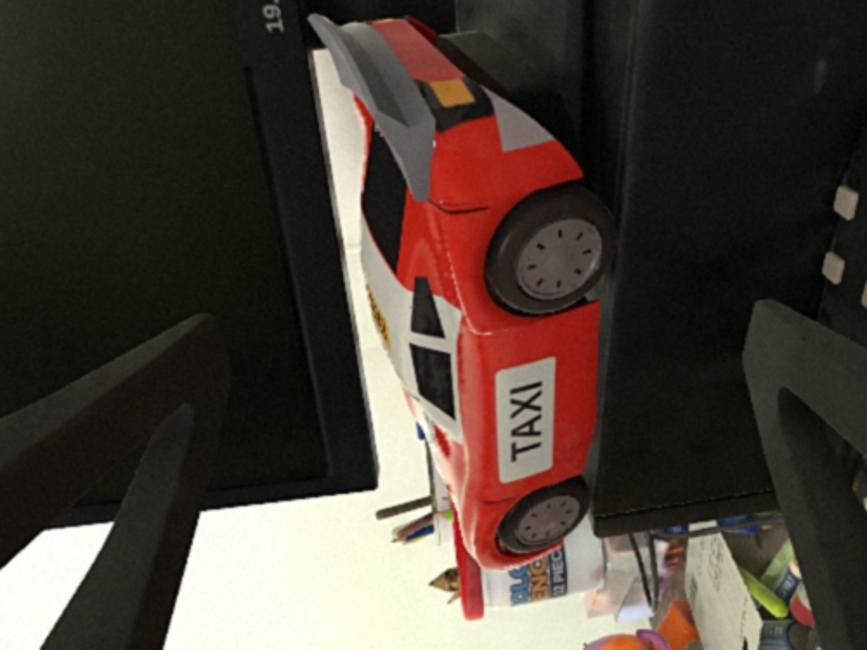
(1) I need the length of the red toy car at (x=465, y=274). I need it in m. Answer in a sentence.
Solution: Along its longest axis, the red toy car at (x=465, y=274) measures 0.201 metres.
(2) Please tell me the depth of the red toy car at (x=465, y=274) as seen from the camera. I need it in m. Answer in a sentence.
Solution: The scene depth at the red toy car at (x=465, y=274) is 0.188 metres.
